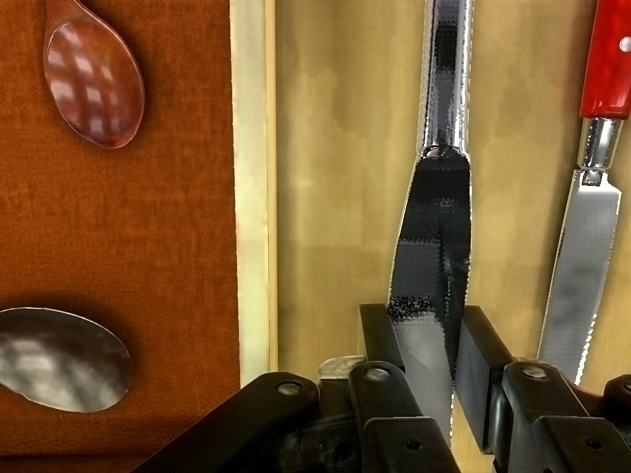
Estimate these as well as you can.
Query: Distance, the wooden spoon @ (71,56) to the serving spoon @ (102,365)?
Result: 6.2 inches
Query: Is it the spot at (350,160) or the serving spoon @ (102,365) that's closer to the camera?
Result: The spot at (350,160)
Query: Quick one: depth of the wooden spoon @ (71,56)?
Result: 11.1 inches
